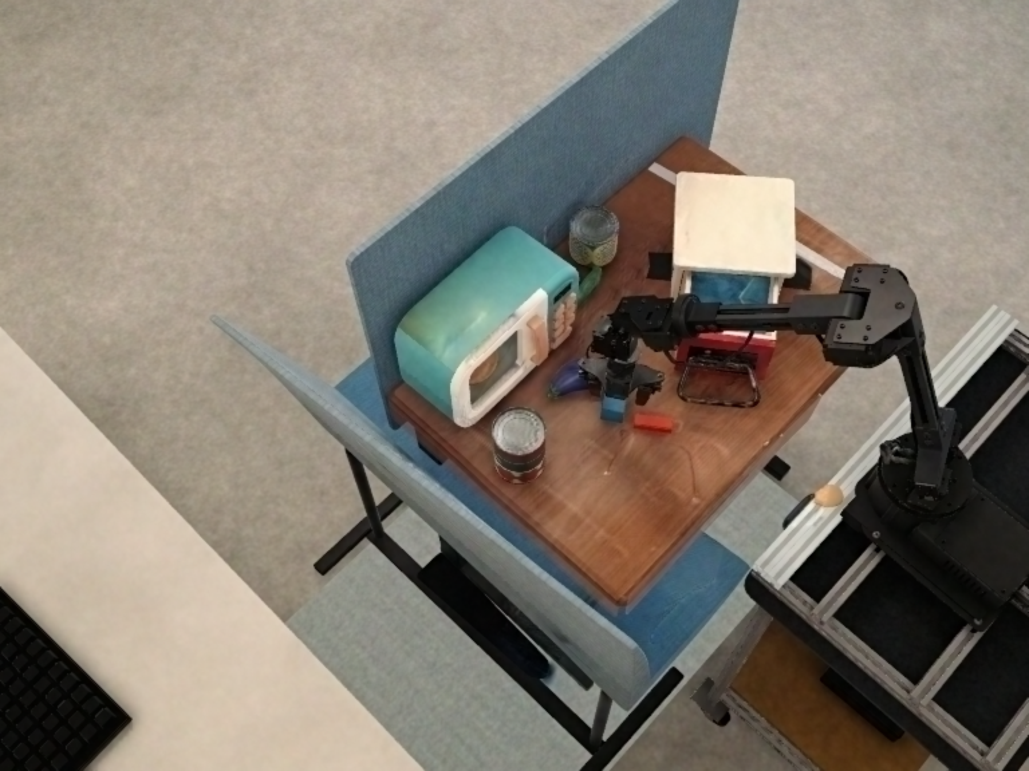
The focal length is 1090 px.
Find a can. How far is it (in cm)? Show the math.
Position in the image: (584, 244)
Opposite edges: (591, 267), (595, 204)
Apparent span = sqrt((595 - 591)**2 + (267 - 204)**2) = 63 px
Real span ~ 8.4 cm
Depth = focal length * real span / apparent span = 1090 * 8.4 / 63 = 145.3 cm
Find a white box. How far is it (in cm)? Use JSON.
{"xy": [717, 216], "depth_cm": 138.9}
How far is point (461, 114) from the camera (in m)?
2.502
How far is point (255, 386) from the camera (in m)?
2.169
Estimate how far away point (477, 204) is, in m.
1.267
